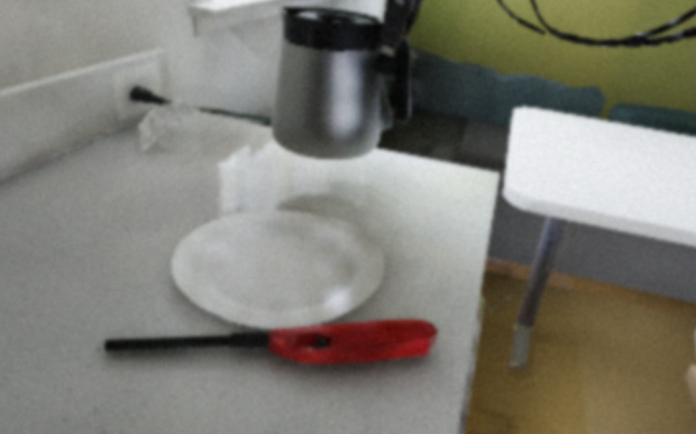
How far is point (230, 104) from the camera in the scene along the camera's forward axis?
1346mm

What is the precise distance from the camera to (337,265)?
23.96 inches

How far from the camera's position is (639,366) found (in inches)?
72.32

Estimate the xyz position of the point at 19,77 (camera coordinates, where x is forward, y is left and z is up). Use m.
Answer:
(0.766, 0.439, 0.184)

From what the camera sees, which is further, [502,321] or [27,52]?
[502,321]

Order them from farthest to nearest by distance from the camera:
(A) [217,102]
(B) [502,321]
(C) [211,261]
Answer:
(B) [502,321]
(A) [217,102]
(C) [211,261]

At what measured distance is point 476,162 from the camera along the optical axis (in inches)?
88.51

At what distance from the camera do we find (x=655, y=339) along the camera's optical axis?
6.506 feet

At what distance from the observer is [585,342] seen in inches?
76.40

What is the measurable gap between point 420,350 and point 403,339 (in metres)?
0.022

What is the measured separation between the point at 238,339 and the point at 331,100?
349 mm

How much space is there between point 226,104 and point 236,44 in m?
0.142

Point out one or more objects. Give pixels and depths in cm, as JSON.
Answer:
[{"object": "white plate", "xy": [341, 259], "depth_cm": 62.0}, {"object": "red long lighter", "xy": [399, 333], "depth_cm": 46.6}, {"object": "steel carafe", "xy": [341, 125], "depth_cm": 70.5}]

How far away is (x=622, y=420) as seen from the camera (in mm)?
1604

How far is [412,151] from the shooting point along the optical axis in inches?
85.67

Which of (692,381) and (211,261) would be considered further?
(692,381)

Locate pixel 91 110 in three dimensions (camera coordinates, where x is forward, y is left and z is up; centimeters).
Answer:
(85.6, 38.6, 15.8)

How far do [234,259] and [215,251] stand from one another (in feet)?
0.083
